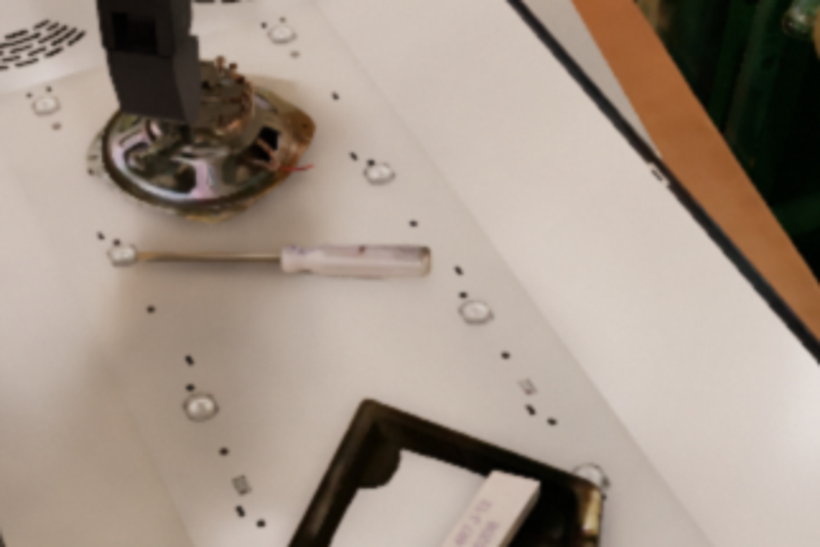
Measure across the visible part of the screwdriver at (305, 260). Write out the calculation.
True size ≈ 15.6 cm
Endpoints: (148, 260), (429, 260)
Apparent size = 429 - 148 = 281 px
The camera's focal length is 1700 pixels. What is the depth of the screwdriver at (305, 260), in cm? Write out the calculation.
Distance = focal length · true size / apparent size = 1700 · 15.6 / 281 = 94.4 cm
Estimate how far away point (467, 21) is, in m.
1.035
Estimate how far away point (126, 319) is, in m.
0.918
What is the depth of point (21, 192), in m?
0.991
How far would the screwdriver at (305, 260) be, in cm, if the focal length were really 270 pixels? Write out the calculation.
Distance = focal length · true size / apparent size = 270 · 15.6 / 281 = 15.0 cm
